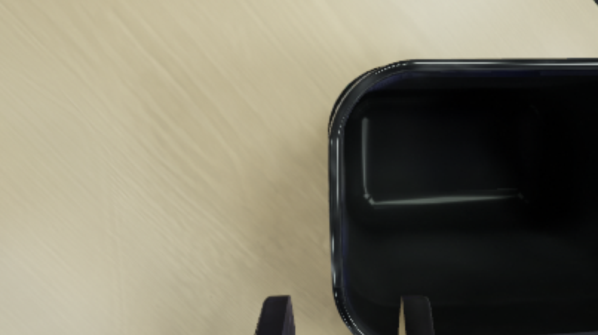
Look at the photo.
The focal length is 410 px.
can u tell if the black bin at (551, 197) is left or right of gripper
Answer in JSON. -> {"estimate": "right"}
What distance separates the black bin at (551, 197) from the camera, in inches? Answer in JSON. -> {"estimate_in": 13.0}
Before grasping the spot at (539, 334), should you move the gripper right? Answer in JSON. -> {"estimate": true}
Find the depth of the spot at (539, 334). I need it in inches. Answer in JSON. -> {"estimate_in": 7.3}
